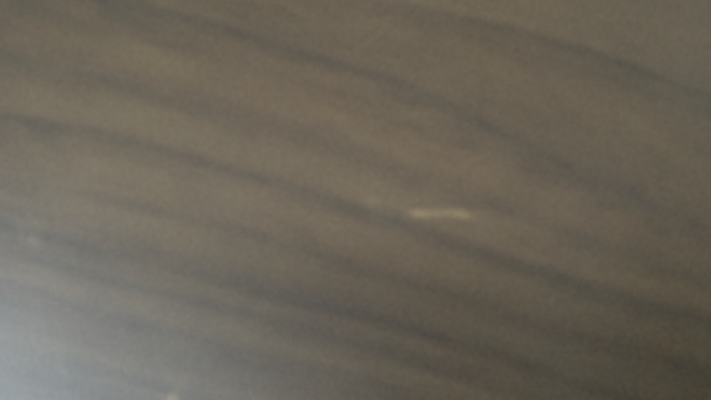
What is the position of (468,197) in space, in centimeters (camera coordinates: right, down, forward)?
(1.6, 0.0, 17.2)

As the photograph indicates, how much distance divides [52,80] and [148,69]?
14mm

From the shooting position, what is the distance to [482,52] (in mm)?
176

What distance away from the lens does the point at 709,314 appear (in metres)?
0.173

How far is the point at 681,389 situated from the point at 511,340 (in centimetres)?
2.4

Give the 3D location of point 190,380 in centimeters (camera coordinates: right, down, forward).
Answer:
(-2.3, 2.5, 16.4)

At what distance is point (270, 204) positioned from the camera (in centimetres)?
16.9

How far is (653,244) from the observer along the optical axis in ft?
0.571

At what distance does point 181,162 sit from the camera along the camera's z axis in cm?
16.9

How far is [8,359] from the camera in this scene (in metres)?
0.162

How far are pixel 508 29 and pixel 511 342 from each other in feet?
0.148

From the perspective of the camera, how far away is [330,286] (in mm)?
168

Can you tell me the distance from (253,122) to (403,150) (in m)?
0.022

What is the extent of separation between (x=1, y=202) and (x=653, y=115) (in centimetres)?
9.3

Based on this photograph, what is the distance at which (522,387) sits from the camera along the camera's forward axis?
0.169 meters

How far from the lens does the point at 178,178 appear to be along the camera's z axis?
0.553 feet

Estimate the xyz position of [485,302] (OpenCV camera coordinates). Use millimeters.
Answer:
(18, 14, 170)
